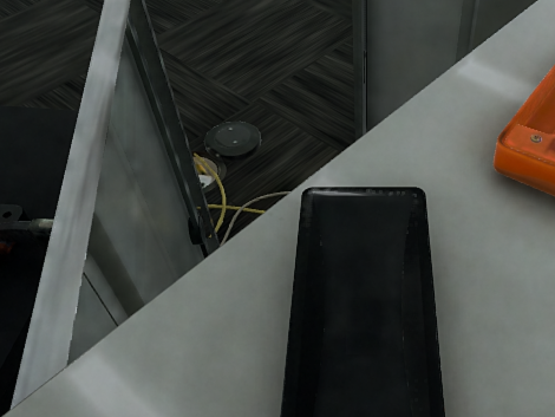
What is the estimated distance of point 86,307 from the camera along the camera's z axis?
358 millimetres

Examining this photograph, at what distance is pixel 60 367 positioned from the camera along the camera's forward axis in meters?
0.268

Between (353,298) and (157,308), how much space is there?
0.083 m

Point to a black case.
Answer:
(354,278)

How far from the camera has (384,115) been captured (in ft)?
3.298

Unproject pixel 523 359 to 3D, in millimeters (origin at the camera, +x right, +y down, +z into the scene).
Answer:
(88, 54, 192)

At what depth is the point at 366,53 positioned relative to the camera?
934mm

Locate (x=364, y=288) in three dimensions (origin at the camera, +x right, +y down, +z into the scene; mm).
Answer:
(29, 27, 187)

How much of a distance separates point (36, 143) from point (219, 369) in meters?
0.519

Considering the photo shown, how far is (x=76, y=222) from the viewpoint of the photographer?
0.330m

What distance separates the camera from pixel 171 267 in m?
0.526

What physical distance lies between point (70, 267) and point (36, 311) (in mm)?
27

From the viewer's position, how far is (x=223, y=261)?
0.790ft

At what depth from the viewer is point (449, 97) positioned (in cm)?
29.9
